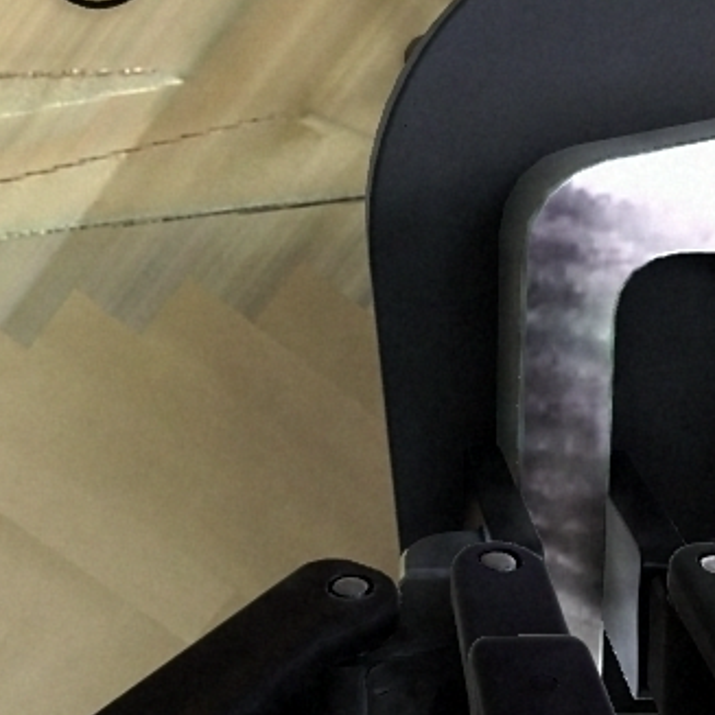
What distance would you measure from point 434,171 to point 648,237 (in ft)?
0.118

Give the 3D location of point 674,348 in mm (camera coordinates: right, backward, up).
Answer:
(53, -167, 2)

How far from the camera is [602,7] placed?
149 mm

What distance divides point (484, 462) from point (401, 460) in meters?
0.017

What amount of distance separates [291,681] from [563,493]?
6.1cm

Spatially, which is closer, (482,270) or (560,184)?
(560,184)

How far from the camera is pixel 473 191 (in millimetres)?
157

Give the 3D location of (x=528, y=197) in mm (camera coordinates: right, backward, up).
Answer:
(26, -145, 24)

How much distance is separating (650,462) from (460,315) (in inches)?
1.67

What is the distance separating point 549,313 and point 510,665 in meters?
0.059

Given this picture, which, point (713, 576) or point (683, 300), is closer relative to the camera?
point (713, 576)

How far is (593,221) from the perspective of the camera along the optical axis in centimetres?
13.9

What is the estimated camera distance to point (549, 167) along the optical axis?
147 millimetres

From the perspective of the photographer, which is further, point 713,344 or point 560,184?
point 713,344

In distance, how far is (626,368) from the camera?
0.550 feet

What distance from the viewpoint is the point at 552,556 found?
0.507 feet

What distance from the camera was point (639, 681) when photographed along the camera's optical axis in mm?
138

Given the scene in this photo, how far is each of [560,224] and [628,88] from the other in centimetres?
3.2

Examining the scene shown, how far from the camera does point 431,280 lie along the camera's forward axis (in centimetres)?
16.2

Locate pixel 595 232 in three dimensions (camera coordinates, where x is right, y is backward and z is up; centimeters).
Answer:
(3.4, -13.9, 1.8)

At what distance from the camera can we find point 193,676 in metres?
0.103
